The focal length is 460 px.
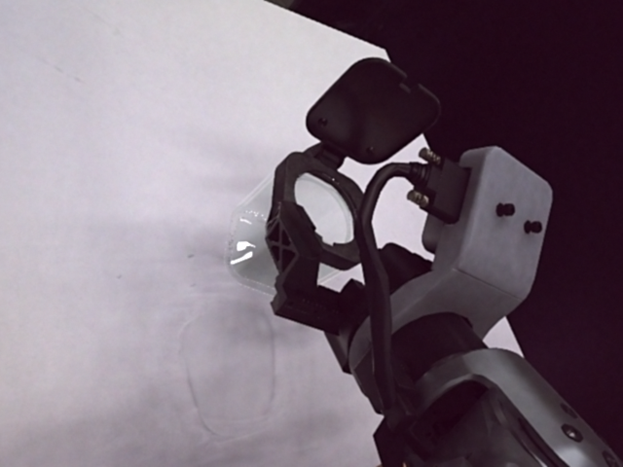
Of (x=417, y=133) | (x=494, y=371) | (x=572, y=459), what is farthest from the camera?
(x=417, y=133)

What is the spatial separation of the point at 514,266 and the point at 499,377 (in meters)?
0.06

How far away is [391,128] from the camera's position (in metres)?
0.32

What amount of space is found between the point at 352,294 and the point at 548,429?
9.5cm

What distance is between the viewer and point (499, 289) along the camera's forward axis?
19.2cm

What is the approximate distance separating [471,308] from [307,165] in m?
0.16

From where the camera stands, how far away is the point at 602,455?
0.14 metres

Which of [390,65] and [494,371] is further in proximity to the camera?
[390,65]

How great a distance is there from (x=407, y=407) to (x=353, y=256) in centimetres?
15.8

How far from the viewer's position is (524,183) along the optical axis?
0.20 metres

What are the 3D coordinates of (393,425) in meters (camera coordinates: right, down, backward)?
(0.028, 0.064, -0.154)

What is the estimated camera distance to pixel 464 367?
160 millimetres

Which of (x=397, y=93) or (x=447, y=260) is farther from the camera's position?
(x=397, y=93)

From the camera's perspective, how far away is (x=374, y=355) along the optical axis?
158 mm

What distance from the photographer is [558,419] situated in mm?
143

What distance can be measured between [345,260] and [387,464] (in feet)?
0.51

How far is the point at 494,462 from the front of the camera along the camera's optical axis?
107mm

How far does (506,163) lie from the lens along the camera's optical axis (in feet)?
0.62

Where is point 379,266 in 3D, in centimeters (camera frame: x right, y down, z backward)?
(2.3, 1.1, -15.9)

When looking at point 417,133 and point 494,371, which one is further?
point 417,133

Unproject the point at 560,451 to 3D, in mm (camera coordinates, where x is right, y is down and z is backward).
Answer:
(71, 62, -133)

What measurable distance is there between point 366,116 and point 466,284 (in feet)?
0.54

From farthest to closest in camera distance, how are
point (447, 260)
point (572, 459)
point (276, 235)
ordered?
1. point (276, 235)
2. point (447, 260)
3. point (572, 459)
